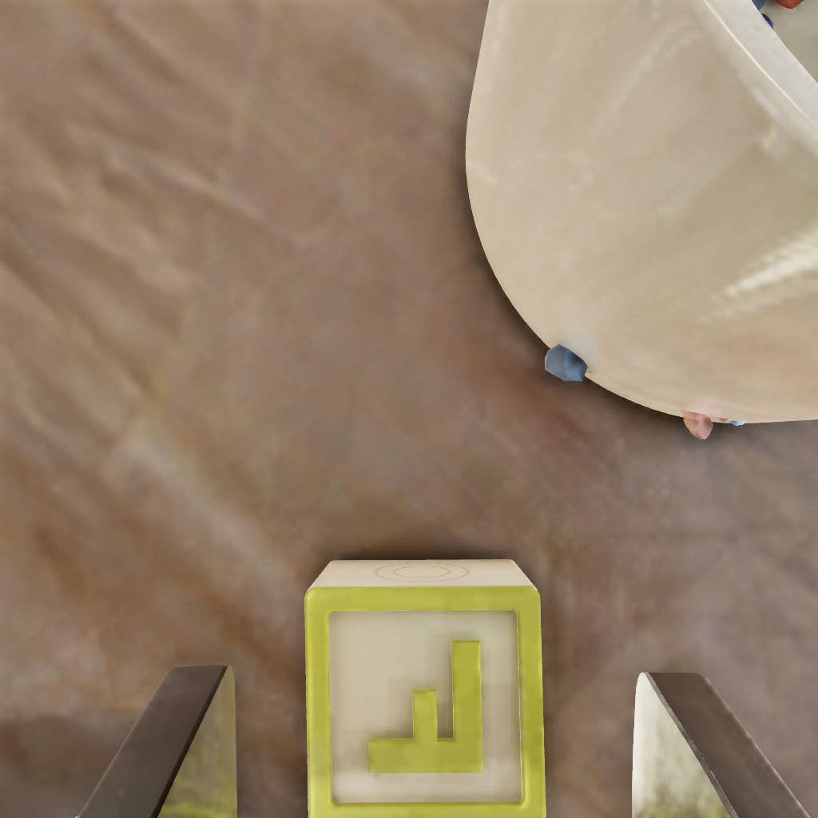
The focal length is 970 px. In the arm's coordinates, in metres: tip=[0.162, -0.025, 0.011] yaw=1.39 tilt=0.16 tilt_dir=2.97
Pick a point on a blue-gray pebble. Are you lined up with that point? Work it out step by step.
Blue-gray pebble: pixel (558, 355)
Spot straight below the gripper: (431, 726)
Offset right in the image ≈ 0.018 m
Offset up in the image ≈ 0.046 m
Image right, in the arm's axes = (cos(yaw), sin(yaw)) = (cos(1.39), sin(1.39)) = (0.180, 0.984)
Image up, in the arm's axes = (-sin(yaw), cos(yaw)) = (-0.984, 0.180)
Move = offset right × image right + offset up × image up = 0.018 × (0.180, 0.984) + 0.046 × (-0.984, 0.180) = (-0.042, 0.026) m
Goal = tip + move = (0.162, -0.025) + (-0.042, 0.026) = (0.120, 0.001) m
Distance to move = √((-0.042)² + 0.026²) = 0.049 m
Lined up (within 0.02 m)? 0.049 ≥ 0.02, so no
